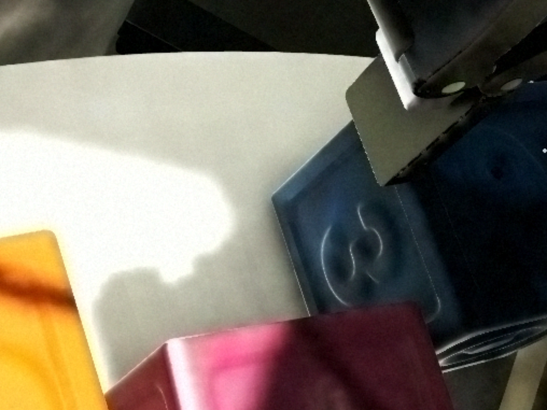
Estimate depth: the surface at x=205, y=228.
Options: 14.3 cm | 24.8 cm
24.8 cm
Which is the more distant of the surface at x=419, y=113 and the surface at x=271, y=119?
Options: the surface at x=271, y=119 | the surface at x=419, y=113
the surface at x=271, y=119
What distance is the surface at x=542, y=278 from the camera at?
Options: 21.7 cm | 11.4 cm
21.7 cm
